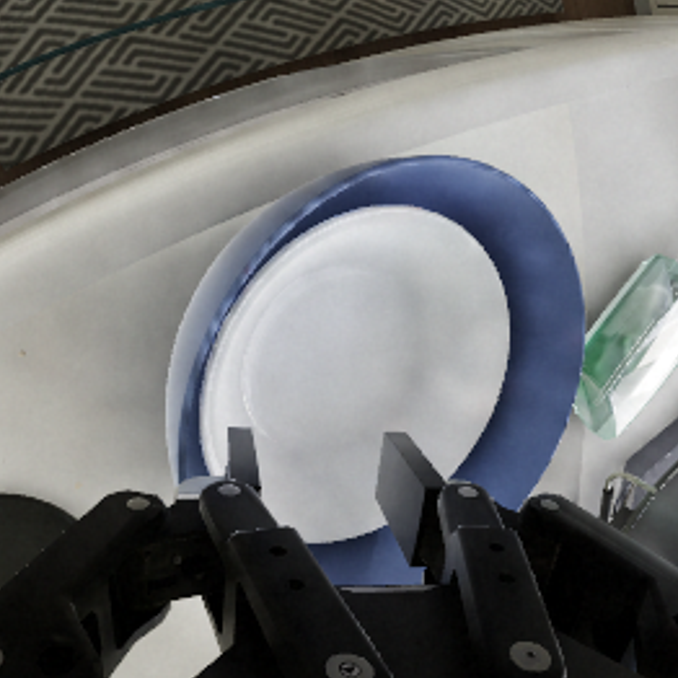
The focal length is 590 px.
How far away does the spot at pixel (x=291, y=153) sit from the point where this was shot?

0.21m

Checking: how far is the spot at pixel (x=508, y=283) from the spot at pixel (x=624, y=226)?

0.15m

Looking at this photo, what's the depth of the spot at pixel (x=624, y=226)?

0.34m

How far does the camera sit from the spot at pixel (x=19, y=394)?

0.19m

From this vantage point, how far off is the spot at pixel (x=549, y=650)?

0.07m

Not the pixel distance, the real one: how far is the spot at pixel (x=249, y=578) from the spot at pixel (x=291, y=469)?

0.16m

